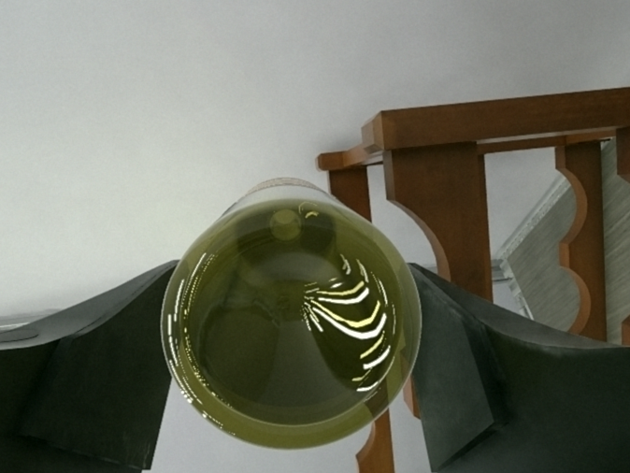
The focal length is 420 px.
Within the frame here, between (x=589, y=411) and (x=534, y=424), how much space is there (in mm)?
16

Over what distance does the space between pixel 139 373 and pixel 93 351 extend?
0.026 m

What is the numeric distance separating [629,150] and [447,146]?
87mm

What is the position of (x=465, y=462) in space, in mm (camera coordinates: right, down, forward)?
(35, 52, 100)

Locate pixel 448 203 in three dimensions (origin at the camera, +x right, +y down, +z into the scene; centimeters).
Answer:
(5.6, -1.4, 18.0)

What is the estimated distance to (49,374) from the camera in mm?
69

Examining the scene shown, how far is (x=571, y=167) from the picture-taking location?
1.319 feet

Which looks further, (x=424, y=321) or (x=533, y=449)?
(x=424, y=321)

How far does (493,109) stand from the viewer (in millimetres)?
172

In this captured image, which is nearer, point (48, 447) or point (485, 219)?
point (48, 447)

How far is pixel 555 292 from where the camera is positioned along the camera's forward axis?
19.47 inches

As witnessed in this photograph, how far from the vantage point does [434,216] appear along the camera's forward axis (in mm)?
180

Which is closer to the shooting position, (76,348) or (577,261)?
(76,348)

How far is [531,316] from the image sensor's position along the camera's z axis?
568mm

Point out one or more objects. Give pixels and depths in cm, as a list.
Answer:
- green wine bottle (266, 349): 12.7 cm
- brown wooden wine rack (410, 139): 17.0 cm

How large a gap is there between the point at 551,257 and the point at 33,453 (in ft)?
1.740

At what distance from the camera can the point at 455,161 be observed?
0.585ft

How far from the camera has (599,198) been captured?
408 mm
